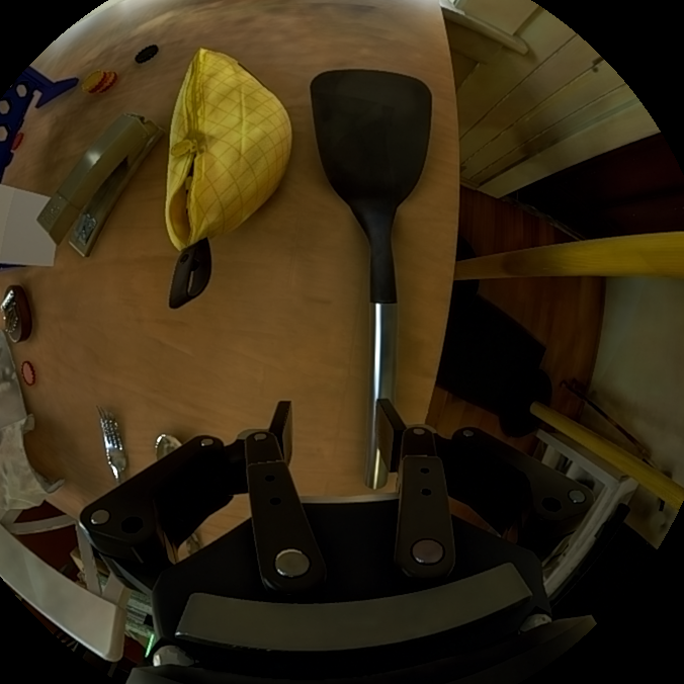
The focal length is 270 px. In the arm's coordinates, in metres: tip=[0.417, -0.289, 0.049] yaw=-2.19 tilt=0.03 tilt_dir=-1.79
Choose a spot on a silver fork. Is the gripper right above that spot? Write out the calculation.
Silver fork: pixel (118, 459)
Going straight down, the gripper lands at: (326, 376)
Offset right in the picture ≈ -0.219 m
Offset up in the picture ≈ -0.098 m
Picture right, in the arm's axes = (cos(yaw), sin(yaw)) = (cos(-2.19), sin(-2.19)) = (-0.580, -0.814)
Picture up, in the arm's axes = (-sin(yaw), cos(yaw)) = (0.814, -0.580)
Move = offset right * picture right + offset up * picture up = -0.219 * (-0.580, -0.814) + (-0.098) * (0.814, -0.580) = (0.047, 0.235) m
Target = tip + move = (0.417, -0.289) + (0.047, 0.235) = (0.464, -0.054) m
Length of the move = sqrt(0.047^2 + 0.235^2) = 0.240 m
Lined up (within 0.02 m)? 0.240 >= 0.02, so no
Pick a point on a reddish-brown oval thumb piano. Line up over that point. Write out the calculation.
Reddish-brown oval thumb piano: pixel (16, 295)
Going straight down, the gripper lands at: (326, 376)
Offset right in the picture ≈ -0.355 m
Offset up in the picture ≈ 0.085 m
Picture right, in the arm's axes = (cos(yaw), sin(yaw)) = (cos(-2.19), sin(-2.19)) = (-0.580, -0.814)
Picture up, in the arm's axes = (-sin(yaw), cos(yaw)) = (0.814, -0.580)
Move = offset right * picture right + offset up * picture up = -0.355 * (-0.580, -0.814) + 0.085 * (0.814, -0.580) = (0.275, 0.240) m
Target = tip + move = (0.417, -0.289) + (0.275, 0.240) = (0.692, -0.049) m
Length of the move = sqrt(0.275^2 + 0.240^2) = 0.365 m
Lined up before the move (within 0.02 m)? 0.365 >= 0.02, so no
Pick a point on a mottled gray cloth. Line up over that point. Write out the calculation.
Mottled gray cloth: pixel (21, 424)
Going straight down, the gripper lands at: (326, 376)
Offset right in the picture ≈ -0.350 m
Offset up in the picture ≈ -0.062 m
Picture right, in the arm's axes = (cos(yaw), sin(yaw)) = (cos(-2.19), sin(-2.19)) = (-0.580, -0.814)
Picture up, in the arm's axes = (-sin(yaw), cos(yaw)) = (0.814, -0.580)
Move = offset right * picture right + offset up * picture up = -0.350 * (-0.580, -0.814) + (-0.062) * (0.814, -0.580) = (0.153, 0.321) m
Target = tip + move = (0.417, -0.289) + (0.153, 0.321) = (0.570, 0.032) m
Length of the move = sqrt(0.153^2 + 0.321^2) = 0.356 m
Lined up before the move (within 0.02 m)? 0.356 >= 0.02, so no
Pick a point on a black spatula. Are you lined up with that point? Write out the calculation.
Black spatula: pixel (394, 110)
Going straight down, the gripper lands at: (326, 376)
Offset right in the picture ≈ 0.048 m
Offset up in the picture ≈ 0.205 m
Picture right, in the arm's axes = (cos(yaw), sin(yaw)) = (cos(-2.19), sin(-2.19)) = (-0.580, -0.814)
Picture up, in the arm's axes = (-sin(yaw), cos(yaw)) = (0.814, -0.580)
Move = offset right * picture right + offset up * picture up = 0.048 * (-0.580, -0.814) + 0.205 * (0.814, -0.580) = (0.139, -0.158) m
Target = tip + move = (0.417, -0.289) + (0.139, -0.158) = (0.556, -0.447) m
Length of the move = sqrt(0.139^2 + (-0.158)^2) = 0.210 m
Lined up (within 0.02 m)? 0.210 >= 0.02, so no
